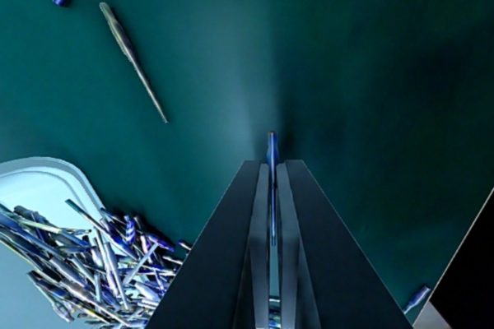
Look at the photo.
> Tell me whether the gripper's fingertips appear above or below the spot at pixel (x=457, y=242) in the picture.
Above.
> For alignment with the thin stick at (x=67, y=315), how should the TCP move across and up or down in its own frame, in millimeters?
Left: 146 millimeters, down: 110 millimeters.
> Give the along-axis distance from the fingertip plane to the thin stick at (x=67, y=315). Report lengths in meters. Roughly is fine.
0.01 meters.
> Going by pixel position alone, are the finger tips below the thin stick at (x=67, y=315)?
No.
